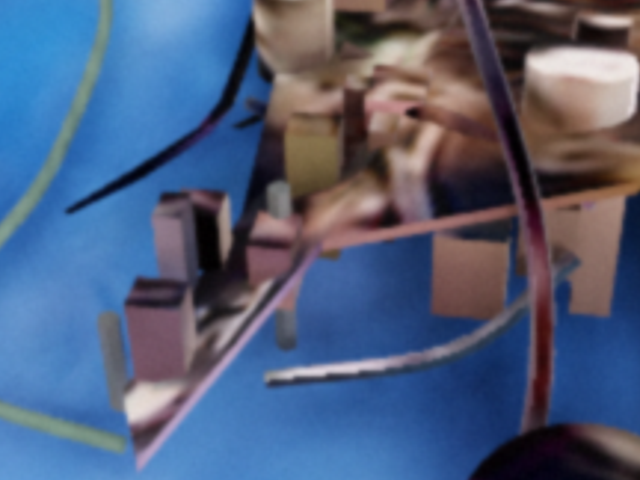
**pixel x=425, y=40 further than 10 cm from cam**
Yes.

**Depth reading at the brown circuit board located at x=333, y=143? (in cm) Just the number.**
16.9

**What's the length of the vector from the brown circuit board located at x=333, y=143 to pixel x=348, y=164? (in cm) Just the number.**
0.7

**From where this photo was taken, how far away is pixel x=517, y=176? (in cm) Just the number.**
15.5

